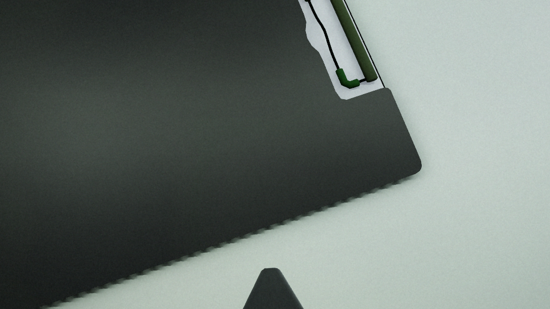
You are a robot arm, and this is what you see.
Is pixel <418, 130> positioned to the left or right of the gripper in this frame?
right
Check whether pixel <19, 174> lies right of the TCP. (Y/N)
N
Ignoring left-right and up-down, how far ahead of the fingers along the approach axis is pixel <19, 174>?
about 0.160m
Could you estimate how far pixel <418, 130> is from the camera?
about 0.304m
